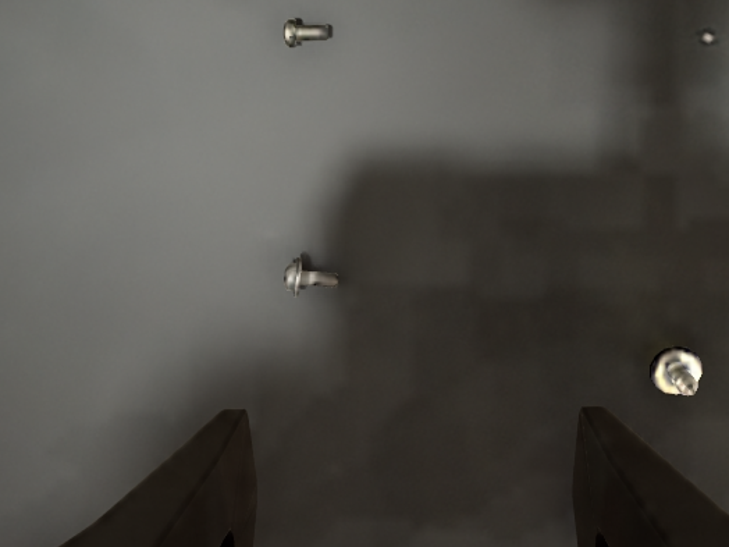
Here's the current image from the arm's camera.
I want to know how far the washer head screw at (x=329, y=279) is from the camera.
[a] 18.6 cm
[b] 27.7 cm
a
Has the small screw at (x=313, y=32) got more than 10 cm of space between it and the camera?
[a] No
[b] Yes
b
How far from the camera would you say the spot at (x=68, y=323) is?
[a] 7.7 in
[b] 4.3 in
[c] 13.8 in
a
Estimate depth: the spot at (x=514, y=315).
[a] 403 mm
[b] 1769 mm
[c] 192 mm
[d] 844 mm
c
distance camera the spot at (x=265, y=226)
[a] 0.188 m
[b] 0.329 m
a
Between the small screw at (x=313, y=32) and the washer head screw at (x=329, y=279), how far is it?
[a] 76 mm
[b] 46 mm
b
